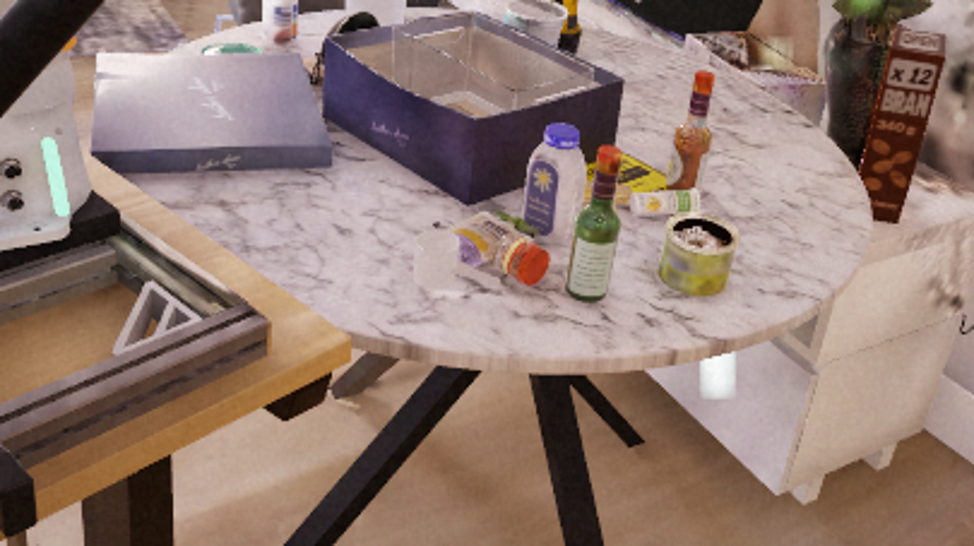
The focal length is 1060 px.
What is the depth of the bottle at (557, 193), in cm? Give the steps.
Actual span ~ 7.0 cm
Edge pixels: (524, 189), (583, 197)
Apparent span = sqrt((583 - 524)**2 + (197 - 189)**2) = 60 px
Distance = focal length * actual span / apparent span = 1060 * 7.0 / 60 = 123.7 cm
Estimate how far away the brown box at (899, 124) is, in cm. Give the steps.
Actual span ~ 8.8 cm
Edge pixels: (873, 118), (925, 131)
Apparent span = sqrt((925 - 873)**2 + (131 - 118)**2) = 54 px
Distance = focal length * actual span / apparent span = 1060 * 8.8 / 54 = 172.7 cm
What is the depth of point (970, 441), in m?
2.182
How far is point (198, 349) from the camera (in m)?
0.839
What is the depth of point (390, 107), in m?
1.323
